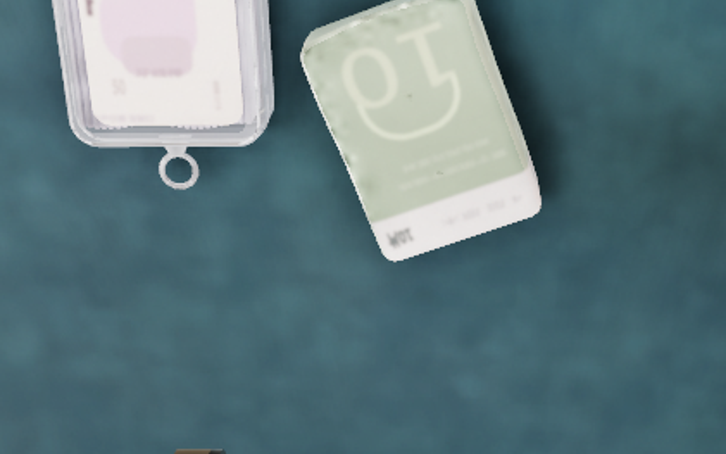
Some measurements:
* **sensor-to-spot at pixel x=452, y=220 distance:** 318mm
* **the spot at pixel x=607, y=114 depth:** 328mm
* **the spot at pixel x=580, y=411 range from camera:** 369mm
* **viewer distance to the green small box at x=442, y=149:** 310mm
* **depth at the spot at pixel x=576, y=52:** 321mm
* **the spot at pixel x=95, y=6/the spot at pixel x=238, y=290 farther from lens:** the spot at pixel x=238, y=290
